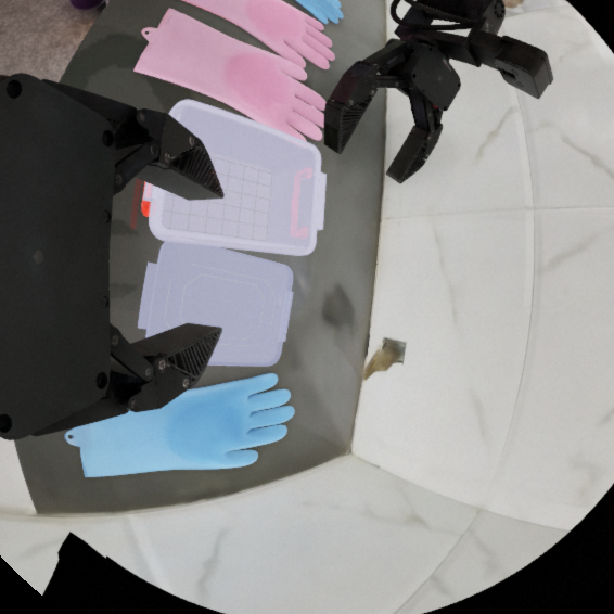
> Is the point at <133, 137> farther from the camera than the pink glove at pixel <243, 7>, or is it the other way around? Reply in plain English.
Of the point at <133, 137> and the pink glove at pixel <243, 7>, the more distant from the viewpoint is the pink glove at pixel <243, 7>.
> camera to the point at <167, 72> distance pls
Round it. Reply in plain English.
The point at <167, 72> lies at roughly 26 centimeters from the camera.
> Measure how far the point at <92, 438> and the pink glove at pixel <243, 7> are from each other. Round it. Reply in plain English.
distance from the point at <92, 438> to the pink glove at pixel <243, 7> is roughly 65 centimeters
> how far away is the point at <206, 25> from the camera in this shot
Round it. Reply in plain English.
The camera depth at the point at <206, 25> is 27 centimeters.
